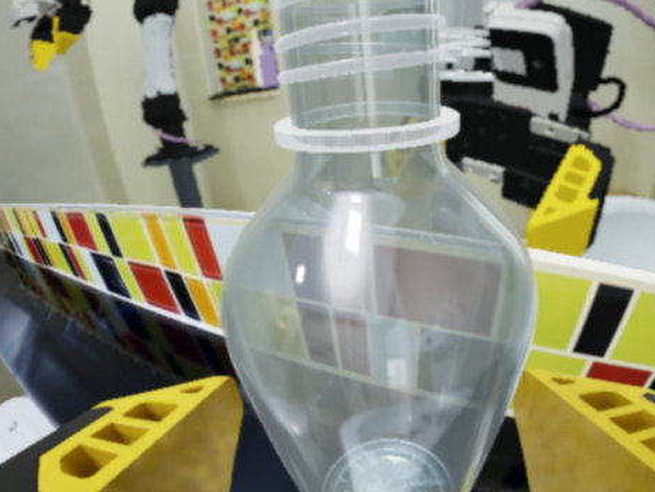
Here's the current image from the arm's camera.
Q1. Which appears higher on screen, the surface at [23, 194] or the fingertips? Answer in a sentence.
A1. The surface at [23, 194] is higher in the shot.

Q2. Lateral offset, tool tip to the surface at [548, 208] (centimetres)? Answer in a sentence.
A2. With respect to the gripper tips, the lateral displacement of the surface at [548, 208] is 5.5 cm right.

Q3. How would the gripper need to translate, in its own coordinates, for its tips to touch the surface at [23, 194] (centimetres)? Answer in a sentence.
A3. For the jaws to reach the surface at [23, 194], they need to travel 38.1 cm left, 3.3 cm up and 21.0 cm forward.

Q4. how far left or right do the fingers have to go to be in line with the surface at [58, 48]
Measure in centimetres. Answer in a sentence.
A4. The left/right displacement of the surface at [58, 48] relative to the tool tip is 19.7 cm left.

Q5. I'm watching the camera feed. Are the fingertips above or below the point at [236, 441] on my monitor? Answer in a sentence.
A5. In the camera image, the fingertips are above the point at [236, 441].

